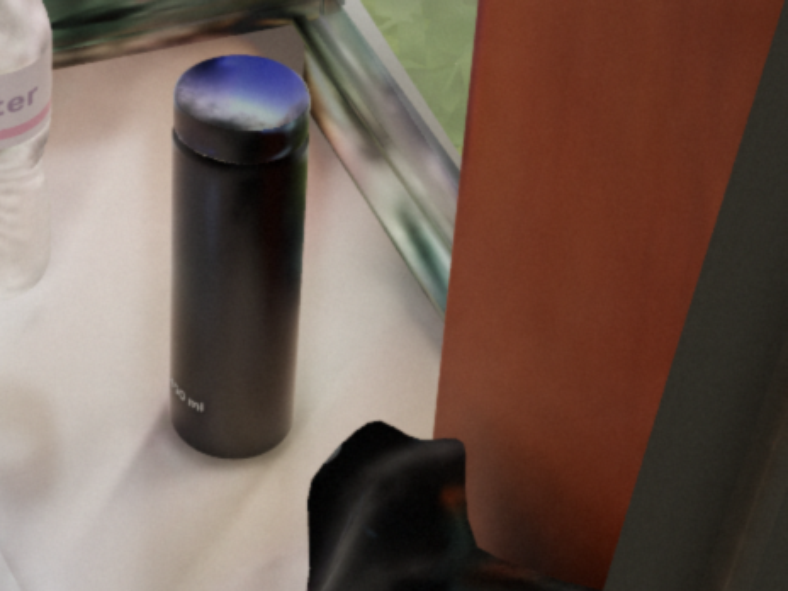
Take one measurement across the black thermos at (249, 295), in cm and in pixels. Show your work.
Physical span ≈ 6.3 cm
Opposite edges: (169, 292), (300, 297)
Span in the image = √((300 − 169)² + (297 − 292)²) = 131 px
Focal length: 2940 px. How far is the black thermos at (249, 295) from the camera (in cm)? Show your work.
Depth = focal length × physical span ÷ span in the image = 2940 × 6.3 ÷ 131 = 141.4 cm
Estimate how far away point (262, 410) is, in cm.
144.3
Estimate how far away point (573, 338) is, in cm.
118.1
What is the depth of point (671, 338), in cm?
109.0
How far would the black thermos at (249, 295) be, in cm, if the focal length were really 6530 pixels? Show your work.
Depth = focal length × physical span ÷ span in the image = 6530 × 6.3 ÷ 131 = 314.0 cm
